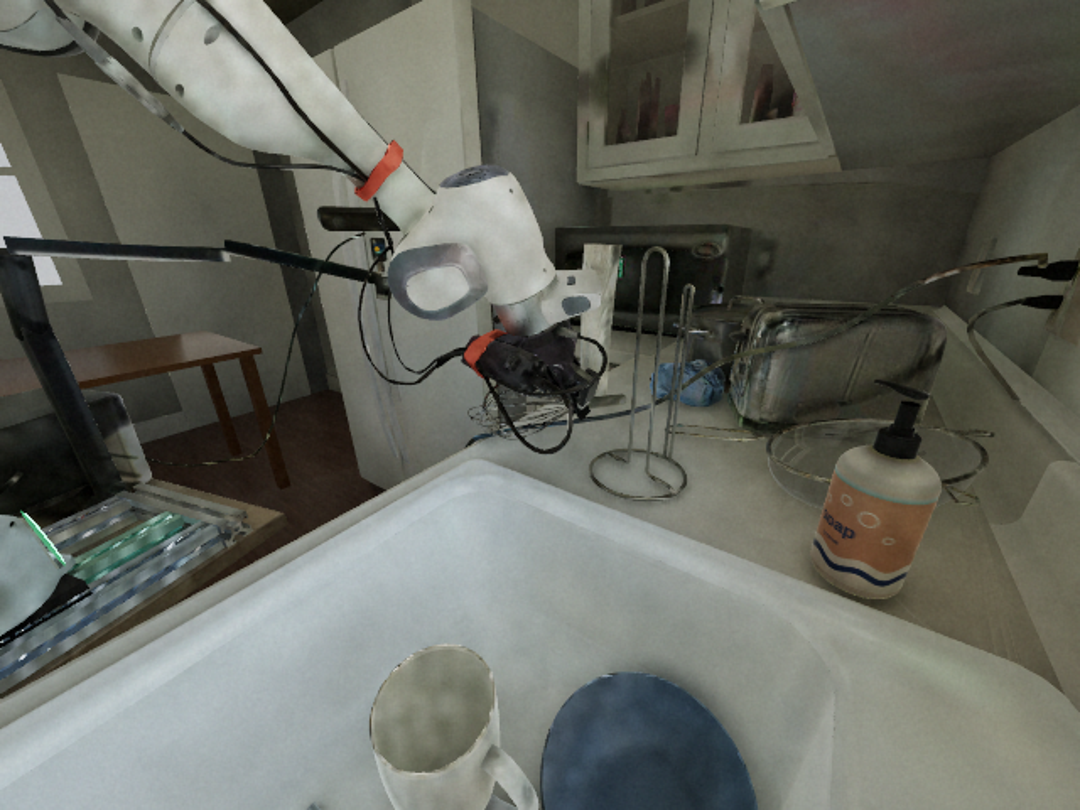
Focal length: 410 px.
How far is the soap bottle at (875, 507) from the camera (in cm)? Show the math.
True size: about 16.6 cm
Edges: (842, 590), (919, 404)
Size in pixels = sqrt((919 - 842)^2 + (590 - 404)^2) = 201 px
Distance from the camera = focal length * true size / size in pixels = 410 * 16.6 / 201 = 33.9 cm
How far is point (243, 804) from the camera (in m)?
0.343
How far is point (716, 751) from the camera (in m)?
0.363
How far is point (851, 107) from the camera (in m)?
0.603
